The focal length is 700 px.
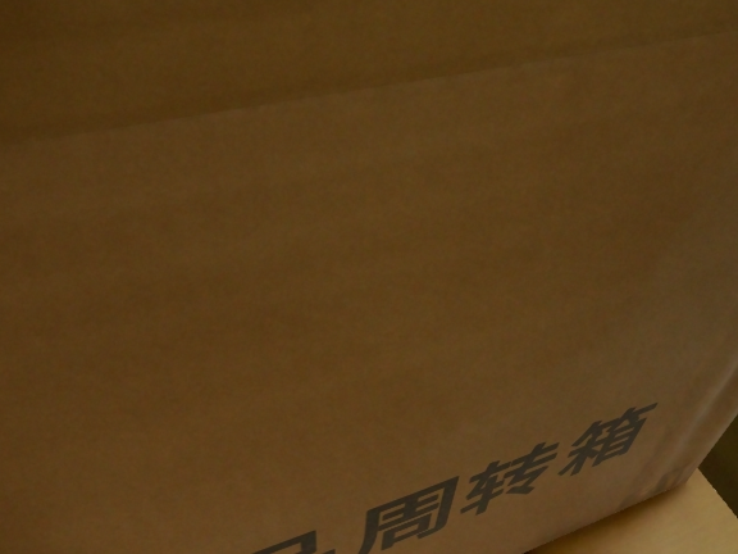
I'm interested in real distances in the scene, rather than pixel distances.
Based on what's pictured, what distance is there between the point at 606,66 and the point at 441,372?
3.51 inches

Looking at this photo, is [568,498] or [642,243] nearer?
[642,243]

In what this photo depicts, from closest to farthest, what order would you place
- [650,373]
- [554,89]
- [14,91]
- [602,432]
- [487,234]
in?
1. [14,91]
2. [554,89]
3. [487,234]
4. [650,373]
5. [602,432]

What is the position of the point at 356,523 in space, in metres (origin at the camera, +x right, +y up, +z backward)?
(-0.004, -0.081, -0.232)

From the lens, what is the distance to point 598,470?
294 millimetres

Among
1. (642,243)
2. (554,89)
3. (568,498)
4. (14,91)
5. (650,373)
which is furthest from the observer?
(568,498)

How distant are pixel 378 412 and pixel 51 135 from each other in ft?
0.37

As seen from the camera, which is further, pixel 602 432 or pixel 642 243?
pixel 602 432

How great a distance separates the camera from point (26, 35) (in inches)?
3.57

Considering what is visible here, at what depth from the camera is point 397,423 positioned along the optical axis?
0.20 m

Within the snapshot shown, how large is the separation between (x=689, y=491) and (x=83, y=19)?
369 millimetres

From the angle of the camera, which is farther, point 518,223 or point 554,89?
point 518,223

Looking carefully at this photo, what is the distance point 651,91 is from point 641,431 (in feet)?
0.60

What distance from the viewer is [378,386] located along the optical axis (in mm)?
179

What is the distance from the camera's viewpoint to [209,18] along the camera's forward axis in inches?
3.83

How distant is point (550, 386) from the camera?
21.9 centimetres

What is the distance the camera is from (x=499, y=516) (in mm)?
283

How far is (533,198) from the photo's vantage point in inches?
5.94

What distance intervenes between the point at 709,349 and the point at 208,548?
184mm

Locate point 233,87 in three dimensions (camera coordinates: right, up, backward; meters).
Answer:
(-0.020, 0.028, -0.107)

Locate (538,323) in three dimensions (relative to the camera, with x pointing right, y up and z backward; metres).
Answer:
(0.046, -0.013, -0.189)

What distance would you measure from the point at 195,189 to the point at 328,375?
0.215 ft

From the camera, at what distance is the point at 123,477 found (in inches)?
6.49
